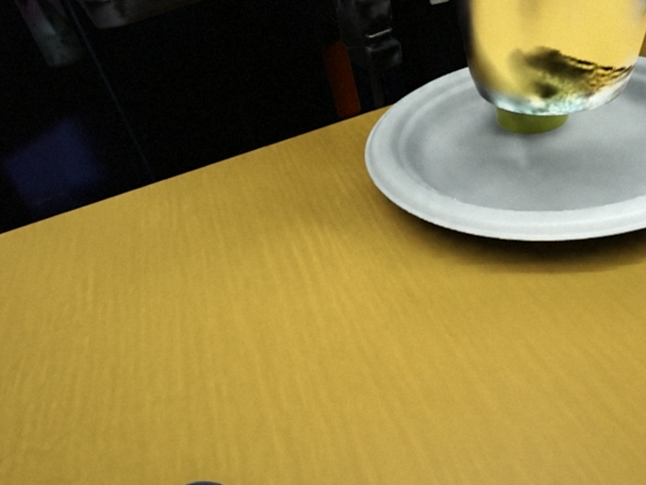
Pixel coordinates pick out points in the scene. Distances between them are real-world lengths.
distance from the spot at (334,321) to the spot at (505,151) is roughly 13 centimetres
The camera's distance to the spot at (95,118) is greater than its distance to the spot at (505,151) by 135 centimetres.
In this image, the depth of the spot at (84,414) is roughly 22 centimetres.
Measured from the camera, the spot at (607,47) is 18 centimetres away.
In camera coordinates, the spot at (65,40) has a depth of 48 centimetres.
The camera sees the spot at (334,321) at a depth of 23 centimetres.
